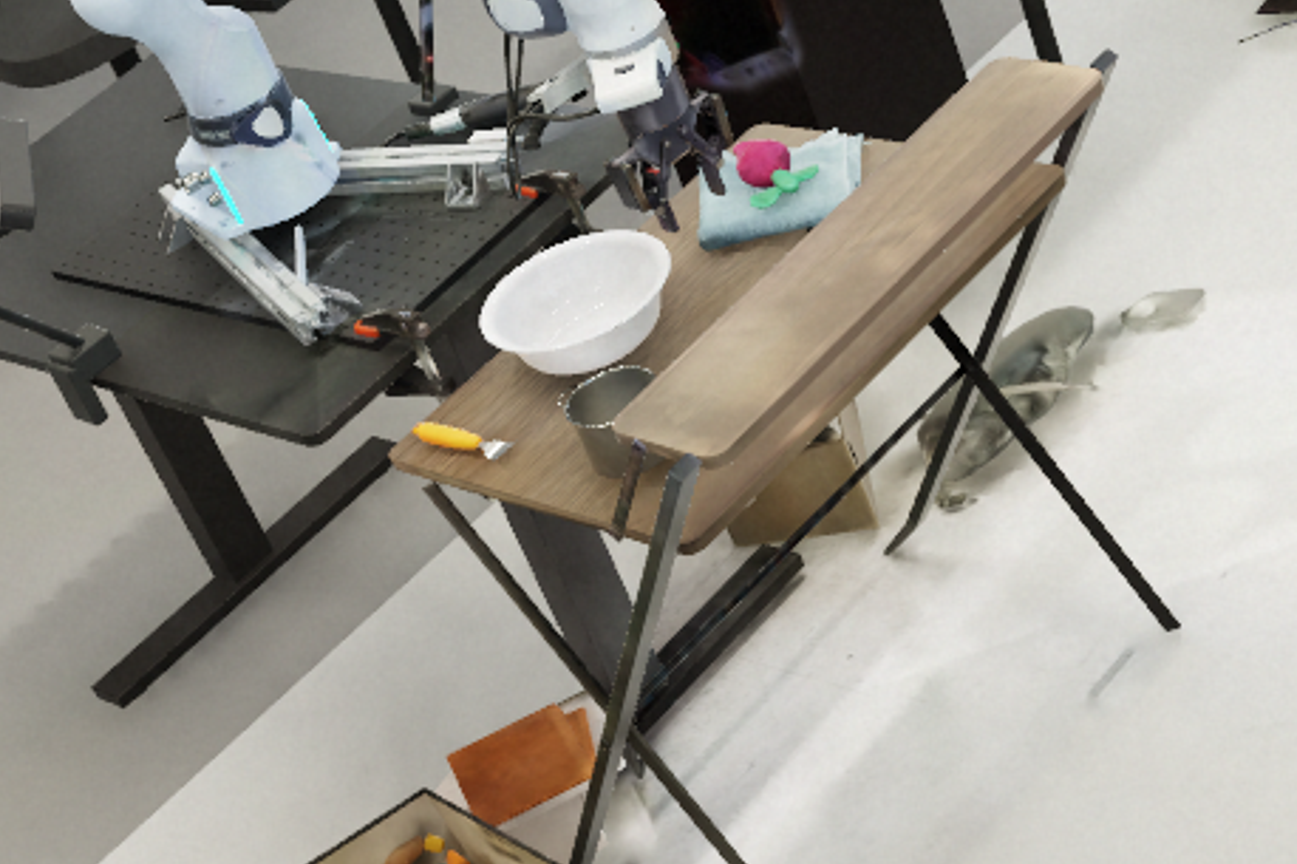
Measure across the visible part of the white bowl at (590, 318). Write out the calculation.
Real size ≈ 20.1 cm
Opposite edges: (496, 348), (670, 260)
Size in the image = √((670 - 496)² + (348 - 260)²) = 195 px
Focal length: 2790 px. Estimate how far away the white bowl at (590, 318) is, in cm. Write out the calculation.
Distance = focal length × real size / size in the image = 2790 × 20.1 / 195 = 287.6 cm
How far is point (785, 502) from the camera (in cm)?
363.5
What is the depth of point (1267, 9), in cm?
435.0
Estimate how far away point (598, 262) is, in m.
2.970
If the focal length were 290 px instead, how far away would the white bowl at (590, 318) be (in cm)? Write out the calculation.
Distance = focal length × real size / size in the image = 290 × 20.1 / 195 = 29.9 cm
